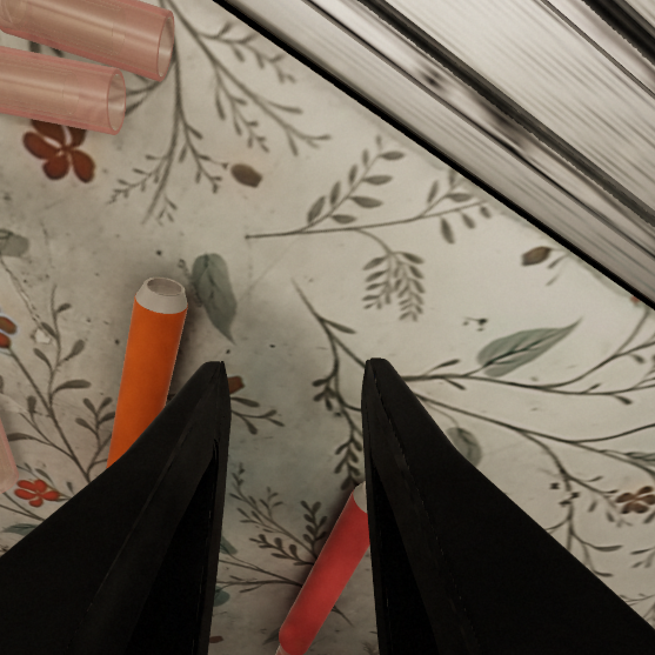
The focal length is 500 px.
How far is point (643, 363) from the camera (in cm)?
16.7
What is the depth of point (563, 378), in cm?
17.0
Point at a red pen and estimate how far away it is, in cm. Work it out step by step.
Position in the image: (342, 552)
Edges: (313, 564), (347, 581)
Apparent size = √((347 − 313)² + (581 − 564)²) = 38 px
True size ≈ 1.5 cm
Depth = focal length × true size / apparent size = 500 × 1.5 / 38 = 19.7 cm
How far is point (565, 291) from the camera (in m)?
0.154
